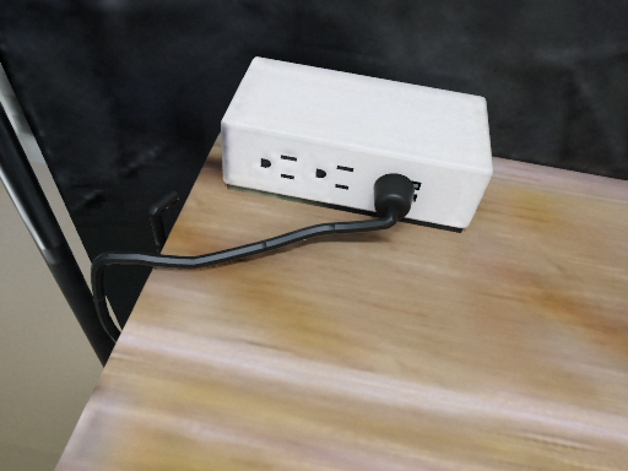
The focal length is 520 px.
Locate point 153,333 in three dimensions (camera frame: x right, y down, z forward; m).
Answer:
(-0.072, 0.044, 0.235)

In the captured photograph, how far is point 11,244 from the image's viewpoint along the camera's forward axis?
4.333ft

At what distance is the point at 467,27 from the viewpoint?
0.28 metres

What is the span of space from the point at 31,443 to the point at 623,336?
1.10 m

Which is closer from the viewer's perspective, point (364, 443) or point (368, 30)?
point (364, 443)

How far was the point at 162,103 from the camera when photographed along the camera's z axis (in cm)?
35.4

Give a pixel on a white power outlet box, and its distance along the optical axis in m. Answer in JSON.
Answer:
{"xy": [362, 129], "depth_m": 0.268}

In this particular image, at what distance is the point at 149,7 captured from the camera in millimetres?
304

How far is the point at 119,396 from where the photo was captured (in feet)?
0.70

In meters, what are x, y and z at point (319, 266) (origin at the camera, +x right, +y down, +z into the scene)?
(0.003, 0.016, 0.267)

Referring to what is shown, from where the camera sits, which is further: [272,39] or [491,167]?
[272,39]

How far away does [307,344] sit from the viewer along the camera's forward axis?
238mm

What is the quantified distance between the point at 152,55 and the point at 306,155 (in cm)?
13.6

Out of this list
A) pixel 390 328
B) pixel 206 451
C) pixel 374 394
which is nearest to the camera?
pixel 206 451

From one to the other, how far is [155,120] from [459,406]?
27.0 centimetres

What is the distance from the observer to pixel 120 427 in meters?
0.21

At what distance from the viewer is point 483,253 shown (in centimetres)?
28.3

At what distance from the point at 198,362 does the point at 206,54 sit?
0.654 ft
